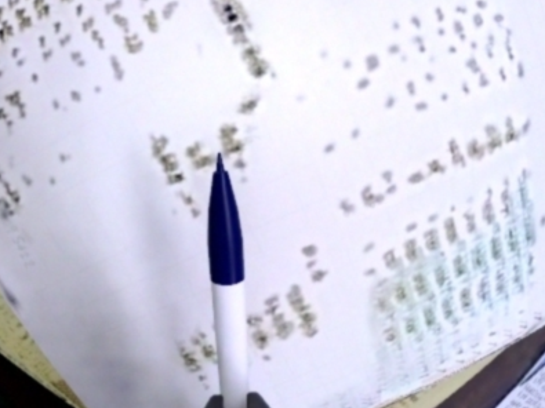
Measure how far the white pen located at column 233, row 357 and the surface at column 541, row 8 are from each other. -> Just about 154 millimeters.
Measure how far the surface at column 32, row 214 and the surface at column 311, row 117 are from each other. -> Just about 93 millimeters.
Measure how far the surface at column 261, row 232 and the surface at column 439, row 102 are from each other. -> Just about 72 millimeters.
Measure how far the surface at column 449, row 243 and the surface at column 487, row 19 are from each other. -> Just about 78 millimeters.
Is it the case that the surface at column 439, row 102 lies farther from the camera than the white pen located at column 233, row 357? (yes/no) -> Yes
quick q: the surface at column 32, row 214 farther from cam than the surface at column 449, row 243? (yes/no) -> No
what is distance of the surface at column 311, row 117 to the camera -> 132 millimeters.
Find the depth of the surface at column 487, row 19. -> 129 millimeters from the camera.
